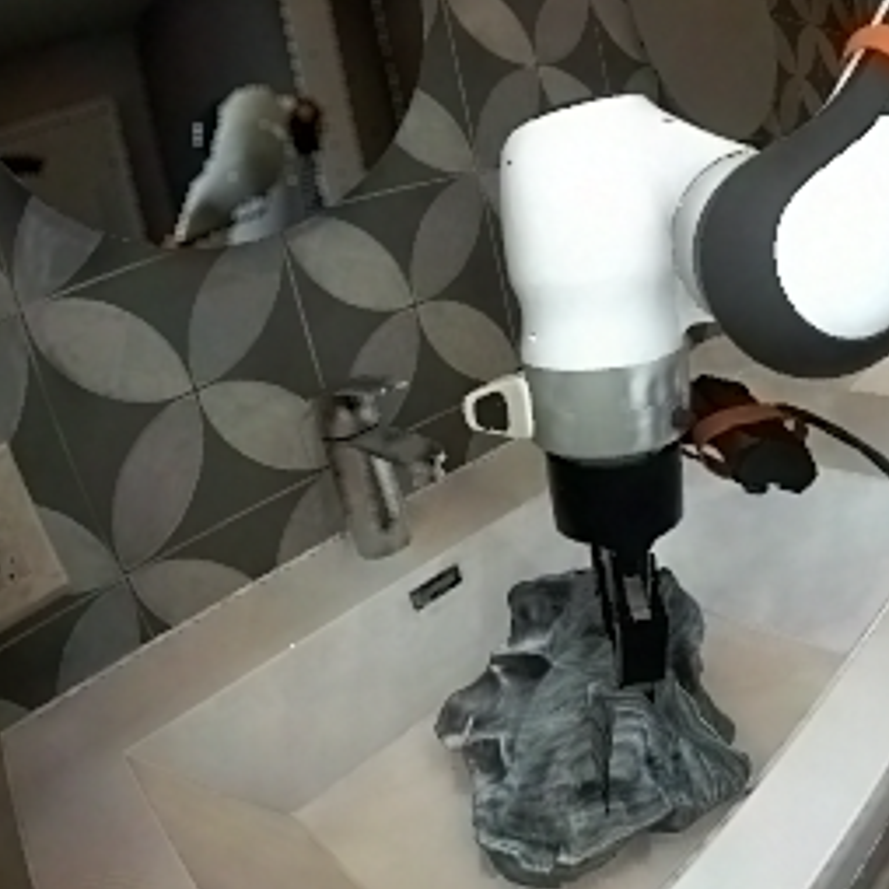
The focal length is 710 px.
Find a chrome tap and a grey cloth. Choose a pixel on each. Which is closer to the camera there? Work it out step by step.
Chrome tap: at (365, 460), depth: about 54.5 cm
Grey cloth: at (547, 775), depth: about 41.8 cm
Compare the depths: 41.8 < 54.5
Closer: grey cloth
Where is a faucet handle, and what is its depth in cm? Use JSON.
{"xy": [330, 404], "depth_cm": 51.9}
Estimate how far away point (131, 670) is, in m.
0.493
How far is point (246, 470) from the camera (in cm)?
56.0
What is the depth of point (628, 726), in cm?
40.3
